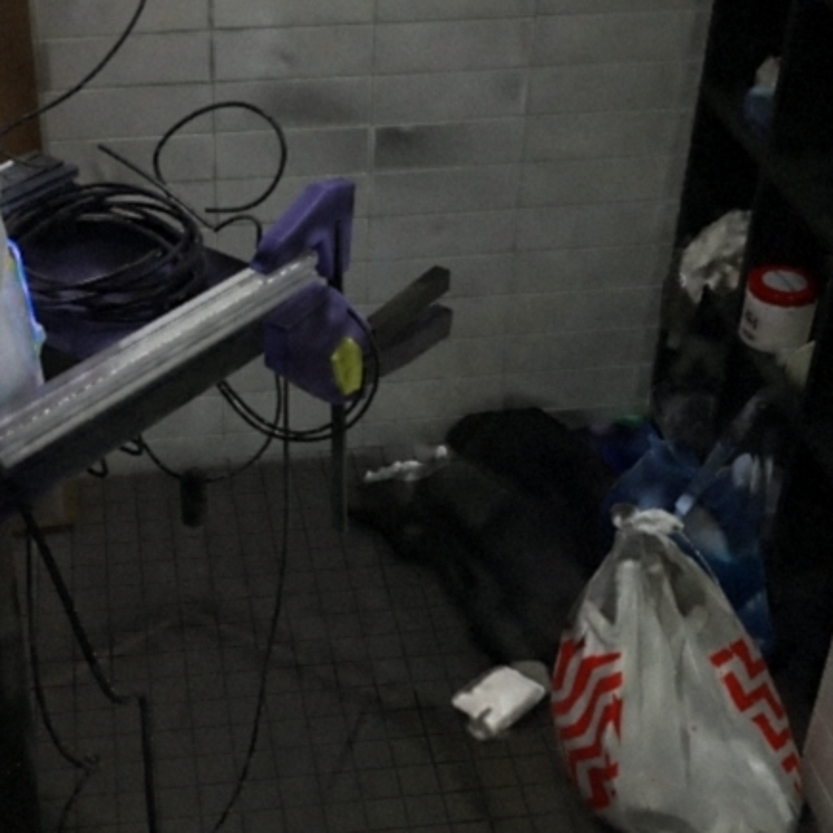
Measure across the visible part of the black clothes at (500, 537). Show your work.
True size: about 17.7 cm
Opposite edges: (454, 587), (531, 505)
Size in pixels = sqrt((531 - 454)^2 + (587 - 505)^2) = 112 px
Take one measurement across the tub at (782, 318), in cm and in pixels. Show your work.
True size: about 12.3 cm
Opposite edges: (767, 351), (788, 266)
Size in pixels = sqrt((788 - 767)^2 + (351 - 266)^2) = 88 px
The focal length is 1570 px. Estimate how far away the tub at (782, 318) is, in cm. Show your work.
Distance = focal length * true size / size in pixels = 1570 * 12.3 / 88 = 219.4 cm
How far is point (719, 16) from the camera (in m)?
2.216
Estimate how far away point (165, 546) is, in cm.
238.8
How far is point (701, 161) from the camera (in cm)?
234.7
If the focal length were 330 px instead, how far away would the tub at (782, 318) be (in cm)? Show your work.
Distance = focal length * true size / size in pixels = 330 * 12.3 / 88 = 46.1 cm
